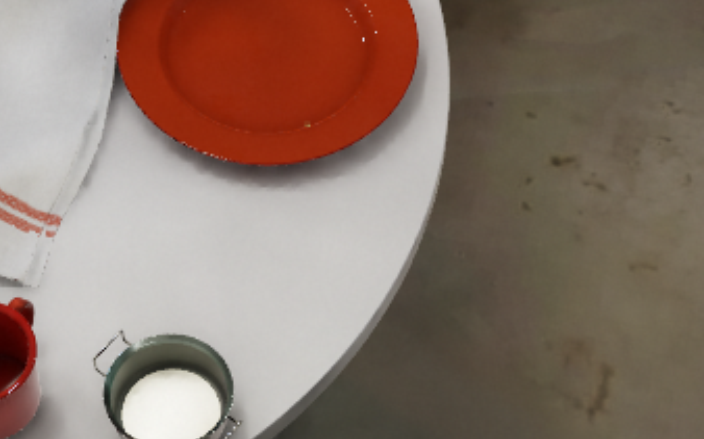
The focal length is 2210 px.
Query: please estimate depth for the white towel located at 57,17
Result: Depth: 6.3 ft.
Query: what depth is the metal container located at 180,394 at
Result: I'd estimate 5.7 ft.
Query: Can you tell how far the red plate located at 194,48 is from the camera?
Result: It's roughly 6.3 ft from the lens.
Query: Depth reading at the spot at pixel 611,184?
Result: Somewhere near 8.9 ft.
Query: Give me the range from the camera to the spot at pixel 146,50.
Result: Roughly 6.2 ft.
